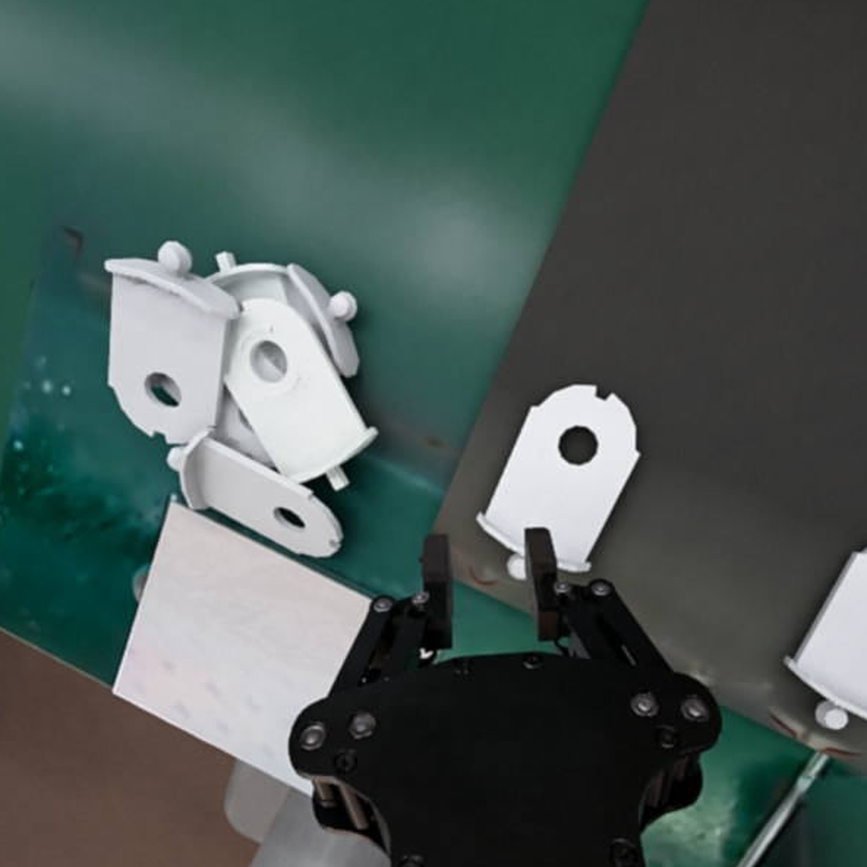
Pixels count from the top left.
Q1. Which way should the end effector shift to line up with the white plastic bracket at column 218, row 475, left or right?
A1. left

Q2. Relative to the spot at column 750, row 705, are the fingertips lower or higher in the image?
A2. higher

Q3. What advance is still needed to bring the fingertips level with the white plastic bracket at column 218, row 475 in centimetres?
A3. 11.2 cm

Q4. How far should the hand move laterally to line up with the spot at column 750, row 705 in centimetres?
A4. right: 13.7 cm

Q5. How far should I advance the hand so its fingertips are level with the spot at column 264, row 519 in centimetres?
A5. 10.9 cm

